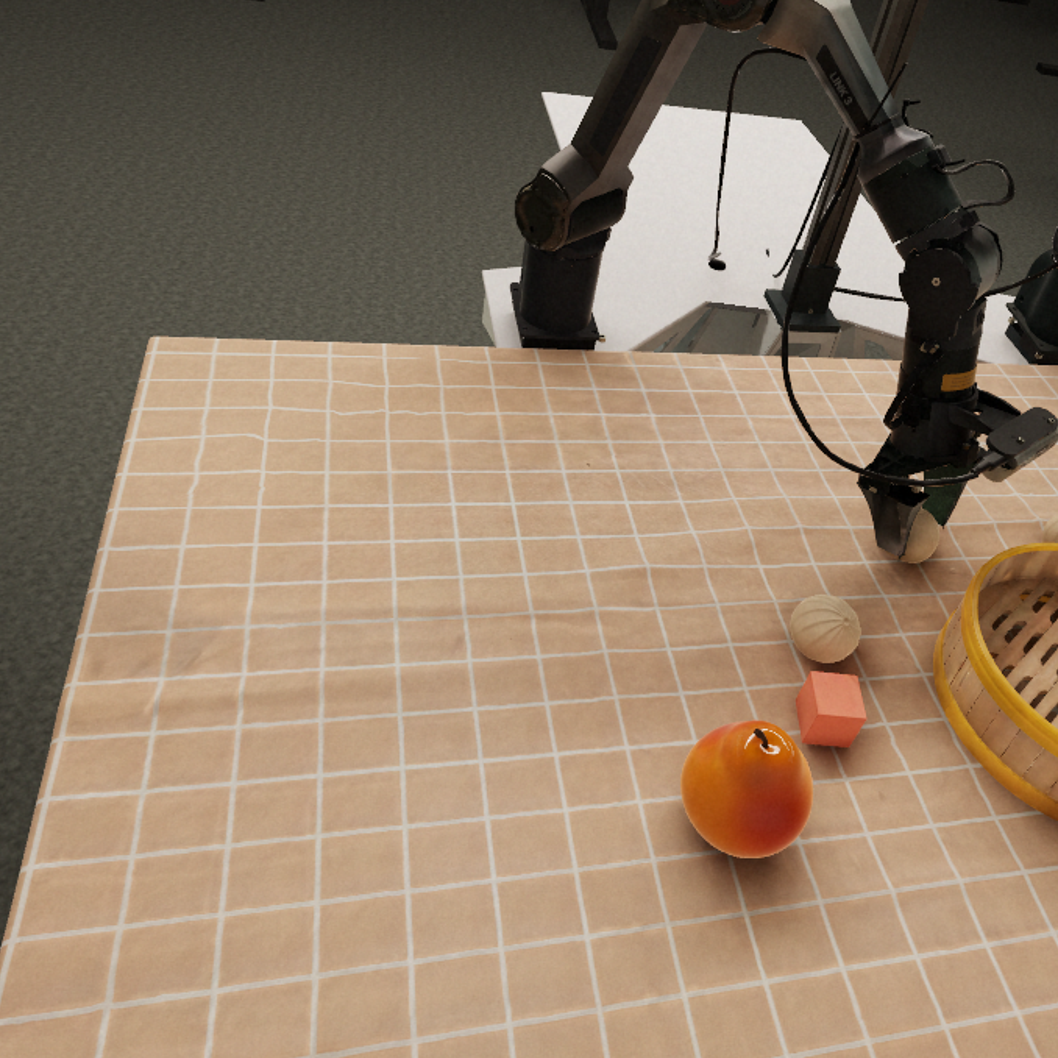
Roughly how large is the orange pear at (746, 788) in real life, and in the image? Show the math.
True span: about 7.9 cm
Endpoints: (716, 727), (778, 851)
Span in the image = sqrt((778 - 716)^2 + (851 - 727)^2) = 139 px
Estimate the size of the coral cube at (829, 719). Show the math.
True span: about 4.8 cm
Endpoints: (827, 745), (834, 674)
Span in the image = sqrt((834 - 827)^2 + (745 - 674)^2) = 71 px
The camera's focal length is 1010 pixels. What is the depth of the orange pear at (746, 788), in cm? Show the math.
Distance = focal length * true span / span in the image = 1010 * 7.9 / 139 = 57.4 cm
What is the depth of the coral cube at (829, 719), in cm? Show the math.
Distance = focal length * true span / span in the image = 1010 * 4.8 / 71 = 68.3 cm
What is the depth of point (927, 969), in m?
0.58
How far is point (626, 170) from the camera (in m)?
0.91
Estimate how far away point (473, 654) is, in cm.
69.1
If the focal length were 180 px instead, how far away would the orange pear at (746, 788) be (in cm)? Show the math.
Distance = focal length * true span / span in the image = 180 * 7.9 / 139 = 10.2 cm
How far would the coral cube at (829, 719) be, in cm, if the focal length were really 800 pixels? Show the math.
Distance = focal length * true span / span in the image = 800 * 4.8 / 71 = 54.1 cm
